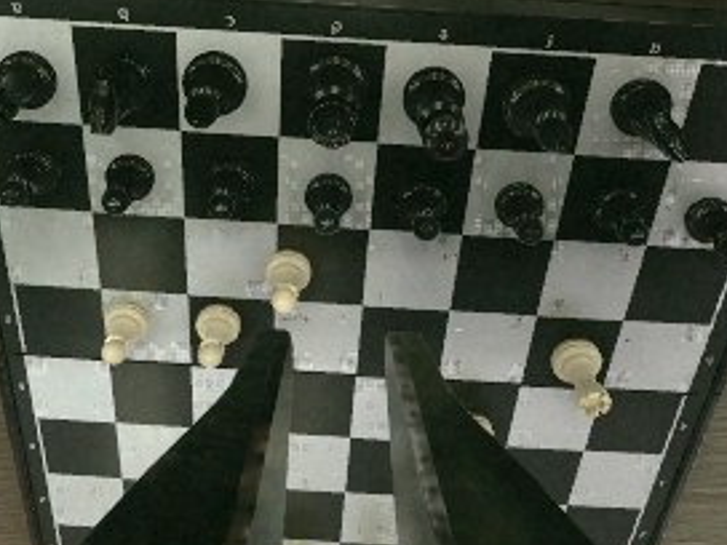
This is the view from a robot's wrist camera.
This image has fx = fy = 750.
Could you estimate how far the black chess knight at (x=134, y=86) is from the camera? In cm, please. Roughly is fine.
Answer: That's 22 centimeters.
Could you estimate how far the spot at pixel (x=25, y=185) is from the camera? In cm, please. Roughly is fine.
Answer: That's 23 centimeters.
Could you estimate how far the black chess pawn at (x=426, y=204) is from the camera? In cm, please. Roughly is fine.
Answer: That's 24 centimeters.
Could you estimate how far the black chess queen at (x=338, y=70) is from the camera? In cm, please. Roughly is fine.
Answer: That's 22 centimeters.
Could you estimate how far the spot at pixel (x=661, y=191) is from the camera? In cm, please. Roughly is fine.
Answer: That's 25 centimeters.
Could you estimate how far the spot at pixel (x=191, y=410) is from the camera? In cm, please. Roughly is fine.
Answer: That's 30 centimeters.
